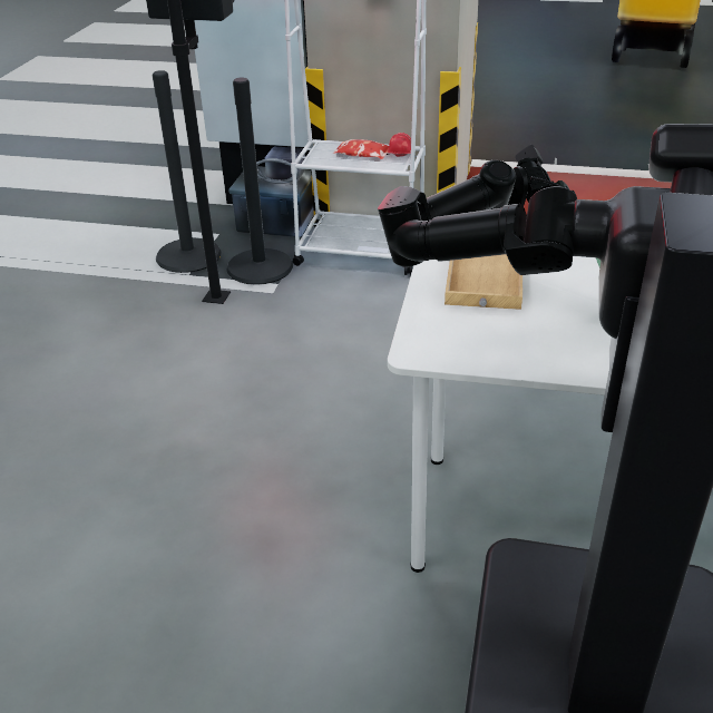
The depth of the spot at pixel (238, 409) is 320 cm.
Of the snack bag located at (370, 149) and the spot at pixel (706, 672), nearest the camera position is the spot at pixel (706, 672).
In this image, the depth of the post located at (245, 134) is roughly 362 cm.
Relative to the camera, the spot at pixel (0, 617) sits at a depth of 247 cm.
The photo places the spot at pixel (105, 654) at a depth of 236 cm.
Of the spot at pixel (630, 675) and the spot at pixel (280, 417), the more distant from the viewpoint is the spot at pixel (280, 417).
